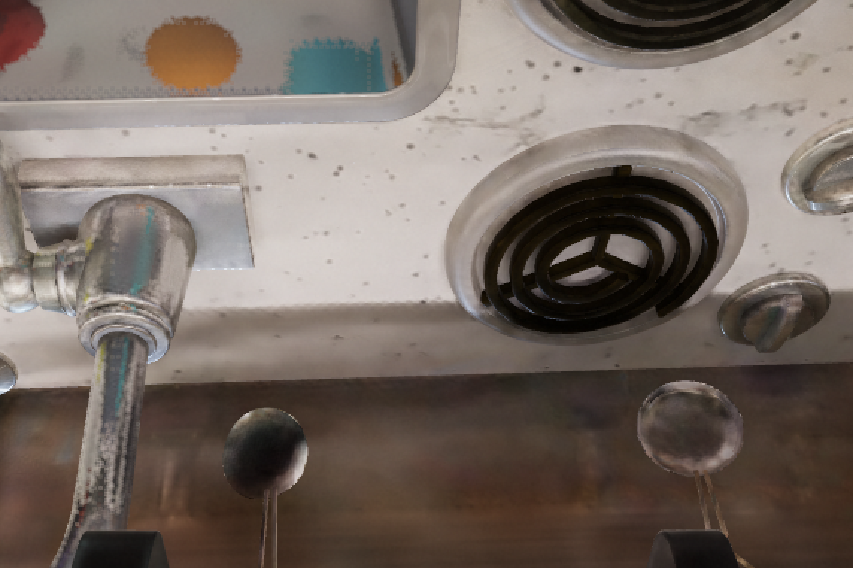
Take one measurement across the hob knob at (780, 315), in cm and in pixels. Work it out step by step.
Actual size ~ 3.5 cm
Edges: (747, 339), (806, 298)
Size in pixels = sqrt((806 - 747)**2 + (339 - 298)**2) = 72 px
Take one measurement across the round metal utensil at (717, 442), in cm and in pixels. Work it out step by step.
Actual size ~ 3.7 cm
Edges: (678, 475), (742, 423)
Size in pixels = sqrt((742 - 678)**2 + (475 - 423)**2) = 82 px
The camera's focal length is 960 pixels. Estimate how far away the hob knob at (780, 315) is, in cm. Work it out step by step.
Depth = focal length * actual size / size in pixels = 960 * 3.5 / 72 = 46.7 cm
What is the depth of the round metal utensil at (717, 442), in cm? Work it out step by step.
Depth = focal length * actual size / size in pixels = 960 * 3.7 / 82 = 43.3 cm
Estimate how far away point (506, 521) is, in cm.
47.2
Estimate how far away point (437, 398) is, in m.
0.514
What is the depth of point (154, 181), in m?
0.381
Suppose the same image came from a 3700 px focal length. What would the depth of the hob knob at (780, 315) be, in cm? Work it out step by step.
Depth = focal length * actual size / size in pixels = 3700 * 3.5 / 72 = 179.9 cm
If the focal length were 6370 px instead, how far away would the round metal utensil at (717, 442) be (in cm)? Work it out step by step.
Depth = focal length * actual size / size in pixels = 6370 * 3.7 / 82 = 287.4 cm
